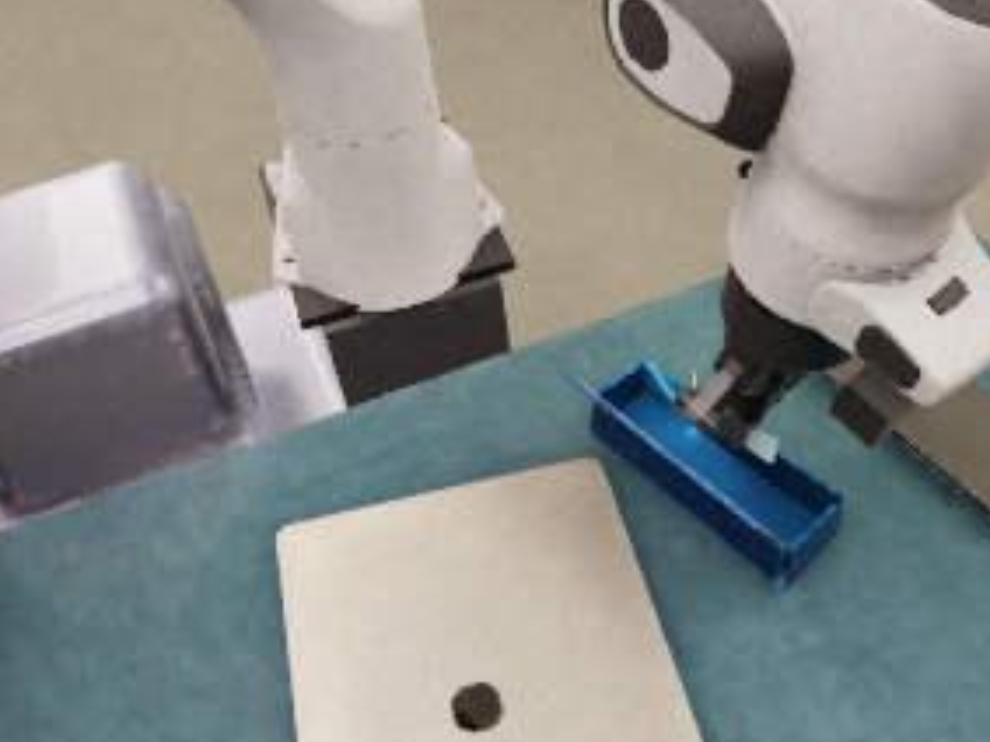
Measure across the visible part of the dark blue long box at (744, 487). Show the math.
Physical size ≈ 17.0 cm
Edge pixels: (615, 381), (821, 551)
Size in the image = √((821 − 615)² + (551 − 381)²) = 267 px
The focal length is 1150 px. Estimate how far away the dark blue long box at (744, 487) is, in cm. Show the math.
Depth = focal length × physical size / size in the image = 1150 × 17.0 / 267 = 73.2 cm
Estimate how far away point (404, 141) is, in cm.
78.9
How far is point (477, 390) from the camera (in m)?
0.807
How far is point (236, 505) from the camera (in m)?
0.763
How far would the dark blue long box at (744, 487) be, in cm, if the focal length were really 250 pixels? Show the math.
Depth = focal length × physical size / size in the image = 250 × 17.0 / 267 = 15.9 cm
